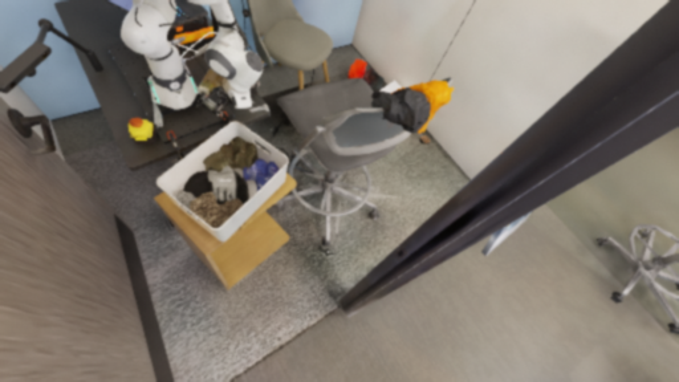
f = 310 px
### How far does the white box near (x=177, y=179) lie from the point of view of this shot in metres? A rough figure will do. Just the number.
1.2

### How much greater is the camera distance to the olive green cloth near (x=242, y=154) than to the point at (x=468, y=208) in metres? A rough figure will do. Just the number.
0.6

### How far is the grey office chair near (x=333, y=142) away from the olive green cloth near (x=242, y=154) in metres? A rough figure will do. Just the number.
0.4

